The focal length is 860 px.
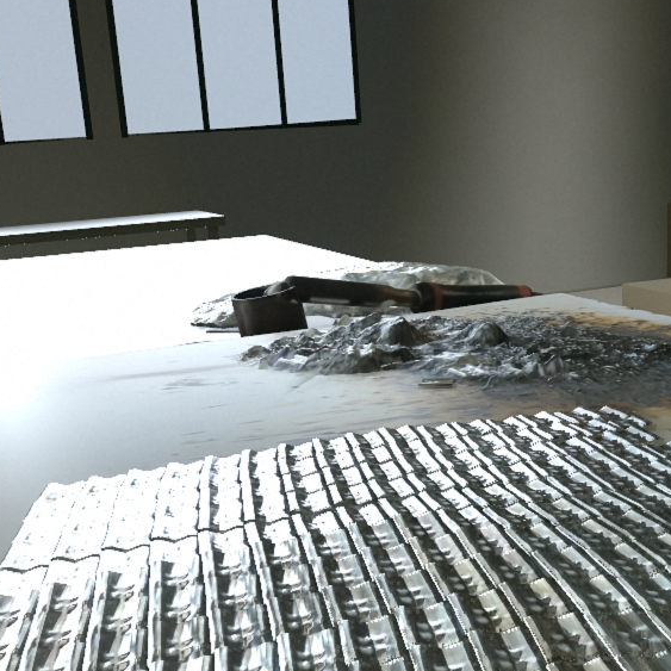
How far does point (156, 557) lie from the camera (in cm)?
25.1

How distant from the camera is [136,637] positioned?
20.9cm

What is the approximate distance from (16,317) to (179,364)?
1.615 ft

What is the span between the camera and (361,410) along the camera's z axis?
1.293 feet

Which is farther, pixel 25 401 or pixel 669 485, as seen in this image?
pixel 25 401

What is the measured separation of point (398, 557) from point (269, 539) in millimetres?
42

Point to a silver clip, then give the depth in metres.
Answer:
(520, 471), 0.302 metres

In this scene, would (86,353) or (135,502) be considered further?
(86,353)

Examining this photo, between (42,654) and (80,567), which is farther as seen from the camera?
(80,567)

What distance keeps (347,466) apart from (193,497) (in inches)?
2.28

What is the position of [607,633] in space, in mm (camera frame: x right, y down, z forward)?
(62, 68, 195)

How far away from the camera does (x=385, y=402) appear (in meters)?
0.41

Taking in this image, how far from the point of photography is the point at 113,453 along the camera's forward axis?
0.36 meters

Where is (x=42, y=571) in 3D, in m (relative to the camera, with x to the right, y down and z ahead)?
(-0.086, 0.069, 0.251)

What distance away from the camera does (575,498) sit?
27.4 centimetres

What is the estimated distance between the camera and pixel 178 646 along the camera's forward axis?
0.676ft

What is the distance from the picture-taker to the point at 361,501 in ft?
0.94

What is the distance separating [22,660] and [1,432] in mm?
219
